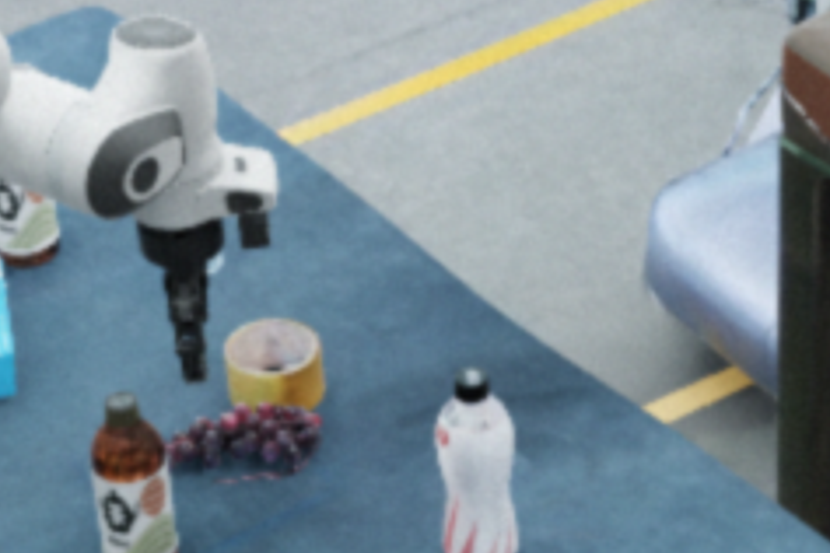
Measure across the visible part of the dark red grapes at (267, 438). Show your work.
True span ≈ 14.0 cm
Edge pixels: (171, 436), (321, 440)
Span in the image = sqrt((321 - 171)^2 + (440 - 436)^2) = 150 px
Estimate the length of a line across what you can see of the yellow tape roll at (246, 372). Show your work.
True span ≈ 8.8 cm
Edge pixels: (228, 367), (321, 361)
Span in the image = sqrt((321 - 228)^2 + (367 - 361)^2) = 93 px
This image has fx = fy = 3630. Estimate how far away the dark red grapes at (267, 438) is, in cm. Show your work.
Distance = focal length * true span / span in the image = 3630 * 14.0 / 150 = 338.8 cm
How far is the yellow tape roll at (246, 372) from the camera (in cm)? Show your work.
Distance = focal length * true span / span in the image = 3630 * 8.8 / 93 = 343.5 cm
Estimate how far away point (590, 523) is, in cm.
326.1
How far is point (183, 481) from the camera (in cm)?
335.9
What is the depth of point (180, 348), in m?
3.144
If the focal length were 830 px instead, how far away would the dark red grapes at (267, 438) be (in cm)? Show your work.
Distance = focal length * true span / span in the image = 830 * 14.0 / 150 = 77.5 cm
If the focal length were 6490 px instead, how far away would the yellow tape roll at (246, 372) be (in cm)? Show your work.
Distance = focal length * true span / span in the image = 6490 * 8.8 / 93 = 614.1 cm
